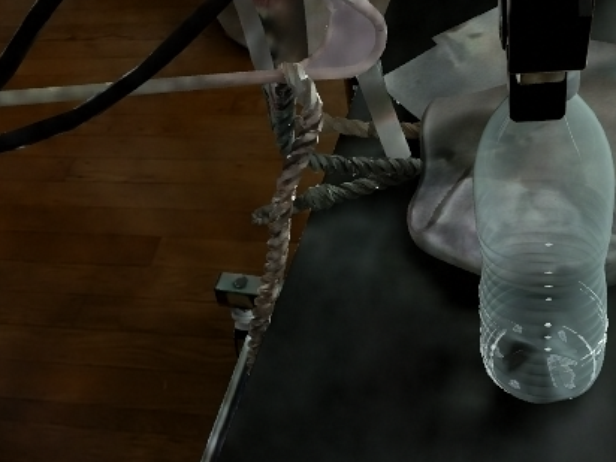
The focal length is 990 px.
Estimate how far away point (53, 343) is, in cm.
120.2
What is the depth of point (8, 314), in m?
1.25
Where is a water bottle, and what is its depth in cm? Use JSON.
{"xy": [539, 356], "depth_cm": 48.0}
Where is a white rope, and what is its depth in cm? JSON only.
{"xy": [298, 150], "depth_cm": 50.8}
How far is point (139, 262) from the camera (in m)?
1.29
